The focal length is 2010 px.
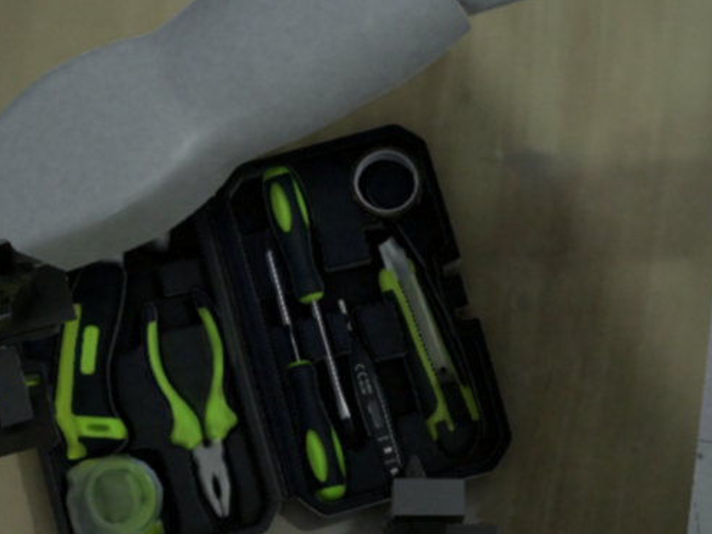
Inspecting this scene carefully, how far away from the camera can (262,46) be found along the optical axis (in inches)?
42.22

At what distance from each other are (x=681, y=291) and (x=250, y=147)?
41.8cm

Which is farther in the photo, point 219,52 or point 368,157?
point 368,157

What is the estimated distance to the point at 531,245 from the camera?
1406 millimetres

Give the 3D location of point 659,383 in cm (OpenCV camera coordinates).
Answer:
(20.9, 8.0, 138.8)

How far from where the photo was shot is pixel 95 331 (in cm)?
135.4

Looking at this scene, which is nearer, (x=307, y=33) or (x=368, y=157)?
(x=307, y=33)

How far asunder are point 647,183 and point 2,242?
1.684ft

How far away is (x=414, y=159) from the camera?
1396 millimetres

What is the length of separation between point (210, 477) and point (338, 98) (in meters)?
0.355

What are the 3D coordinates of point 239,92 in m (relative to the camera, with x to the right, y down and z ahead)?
(-0.063, -0.094, 1.080)

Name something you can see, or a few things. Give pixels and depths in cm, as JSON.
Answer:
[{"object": "black voltage tester pen", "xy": [386, 448], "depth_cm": 134.5}, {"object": "small screwdriver", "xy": [324, 442], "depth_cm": 133.9}, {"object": "green handled screwdriver", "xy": [311, 290], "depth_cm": 136.2}, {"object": "green tape measure", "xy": [121, 484], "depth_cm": 133.1}, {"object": "tape roll", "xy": [380, 153], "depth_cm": 138.4}, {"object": "green handled pliers", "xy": [216, 416], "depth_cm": 135.2}]

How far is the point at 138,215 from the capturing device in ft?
3.631

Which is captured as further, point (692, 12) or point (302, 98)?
point (692, 12)

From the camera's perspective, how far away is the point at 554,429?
1.380 metres

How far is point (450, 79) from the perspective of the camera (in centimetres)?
142.9

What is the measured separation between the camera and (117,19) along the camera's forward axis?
1.433 m

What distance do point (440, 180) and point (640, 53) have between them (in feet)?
0.560
